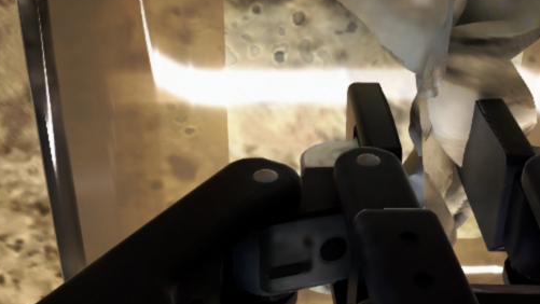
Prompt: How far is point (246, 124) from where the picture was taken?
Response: Roughly 23.0 cm from the viewpoint.

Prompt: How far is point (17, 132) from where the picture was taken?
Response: Roughly 23.2 cm from the viewpoint.

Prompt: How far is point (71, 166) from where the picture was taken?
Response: Roughly 17.4 cm from the viewpoint.

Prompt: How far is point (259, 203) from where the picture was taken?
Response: Roughly 11.2 cm from the viewpoint.

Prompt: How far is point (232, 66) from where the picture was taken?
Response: Roughly 22.1 cm from the viewpoint.

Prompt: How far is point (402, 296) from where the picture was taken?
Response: Roughly 8.5 cm from the viewpoint.

